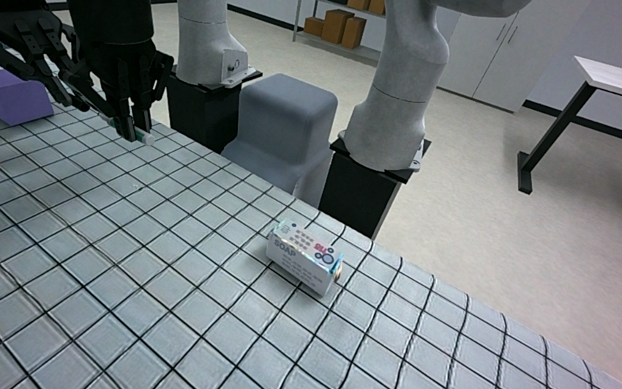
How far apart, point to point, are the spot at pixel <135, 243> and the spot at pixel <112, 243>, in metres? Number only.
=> 0.027
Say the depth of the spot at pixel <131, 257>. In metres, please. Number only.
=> 0.367
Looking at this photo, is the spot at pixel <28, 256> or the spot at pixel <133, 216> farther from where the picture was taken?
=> spot at pixel <133, 216>
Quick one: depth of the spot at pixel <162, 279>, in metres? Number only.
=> 0.354
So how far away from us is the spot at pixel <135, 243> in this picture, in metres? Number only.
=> 0.383
